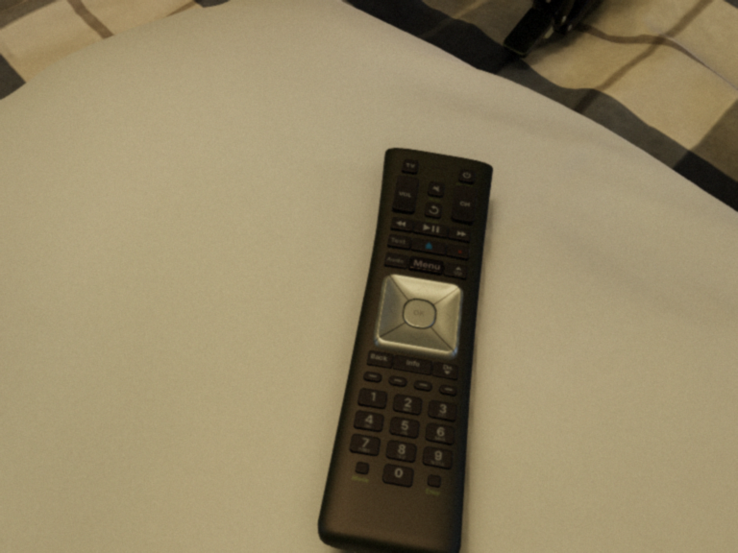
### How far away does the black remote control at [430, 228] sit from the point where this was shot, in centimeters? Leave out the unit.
30.0

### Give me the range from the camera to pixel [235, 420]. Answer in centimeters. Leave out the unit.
28.8

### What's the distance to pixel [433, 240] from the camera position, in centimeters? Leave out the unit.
29.8

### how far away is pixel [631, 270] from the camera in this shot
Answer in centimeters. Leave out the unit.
33.8

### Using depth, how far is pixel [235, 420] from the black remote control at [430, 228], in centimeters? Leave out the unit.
11.6

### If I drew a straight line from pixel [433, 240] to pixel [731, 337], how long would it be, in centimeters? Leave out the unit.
14.3

